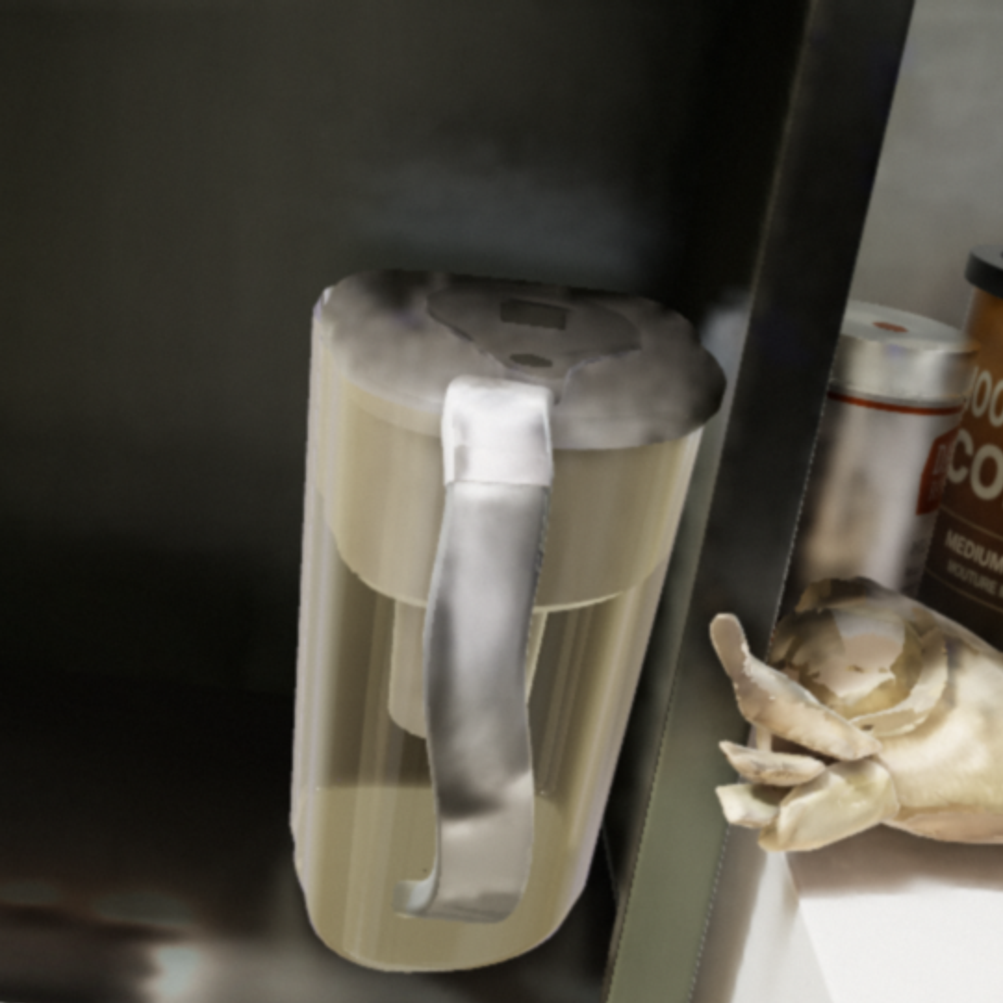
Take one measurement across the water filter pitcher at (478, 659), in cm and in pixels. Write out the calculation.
Actual span ≈ 12.9 cm
Edge pixels: (300, 613), (633, 699)
Span in the image = √((633 - 300)² + (699 - 613)²) = 344 px
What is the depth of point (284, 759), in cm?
89.1
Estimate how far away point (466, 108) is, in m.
0.88
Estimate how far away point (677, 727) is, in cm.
63.6
